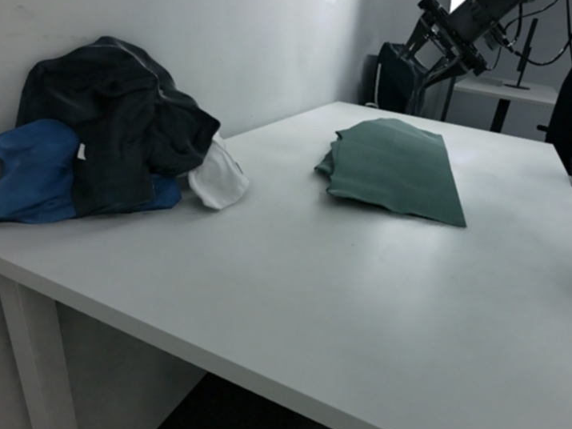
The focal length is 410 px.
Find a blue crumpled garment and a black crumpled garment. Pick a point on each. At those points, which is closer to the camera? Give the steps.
Blue crumpled garment: at (25, 187), depth: about 52.5 cm
Black crumpled garment: at (148, 127), depth: about 59.3 cm
Depths: 52.5 < 59.3
Answer: blue crumpled garment
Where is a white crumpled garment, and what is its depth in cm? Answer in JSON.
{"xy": [218, 168], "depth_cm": 67.3}
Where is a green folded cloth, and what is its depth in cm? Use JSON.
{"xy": [425, 186], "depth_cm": 82.0}
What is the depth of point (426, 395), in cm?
35.9
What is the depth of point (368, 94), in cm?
212.6
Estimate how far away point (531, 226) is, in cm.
73.5
